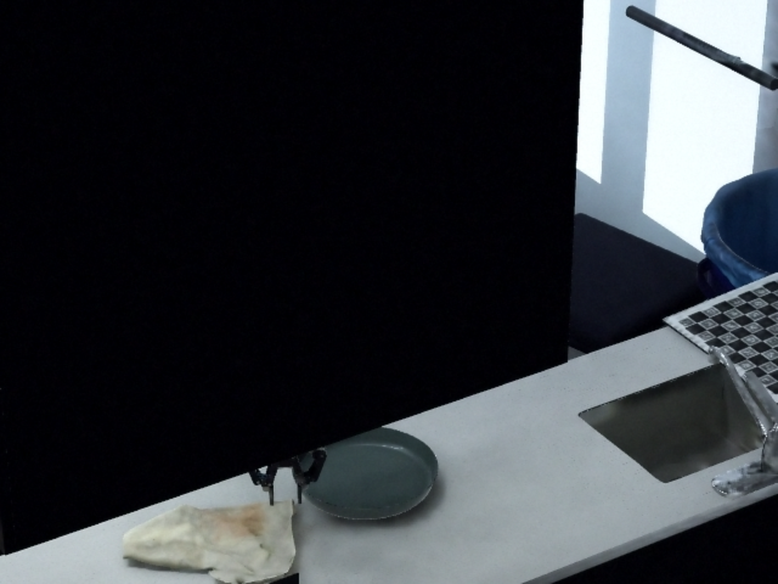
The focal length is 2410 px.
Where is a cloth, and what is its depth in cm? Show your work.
Position in the image: (216, 537)
Edge pixels: (122, 549), (294, 539)
Size in the image = sqrt((294 - 122)**2 + (549 - 539)**2) = 172 px
Real size ~ 28.0 cm
Distance from the camera = focal length * real size / size in the image = 2410 * 28.0 / 172 = 392.3 cm
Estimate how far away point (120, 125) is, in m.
2.932
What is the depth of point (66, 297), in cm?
300.0
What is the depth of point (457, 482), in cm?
413.2
